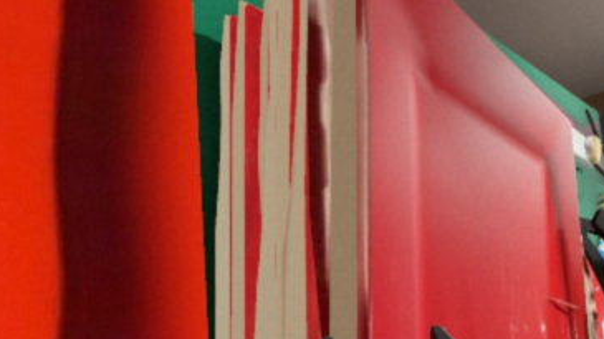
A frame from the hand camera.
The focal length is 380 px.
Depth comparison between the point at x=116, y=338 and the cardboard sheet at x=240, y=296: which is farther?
the cardboard sheet at x=240, y=296
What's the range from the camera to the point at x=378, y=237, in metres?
0.118 m
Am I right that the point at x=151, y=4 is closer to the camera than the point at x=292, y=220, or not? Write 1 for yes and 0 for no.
0
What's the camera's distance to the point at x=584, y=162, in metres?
0.546 m
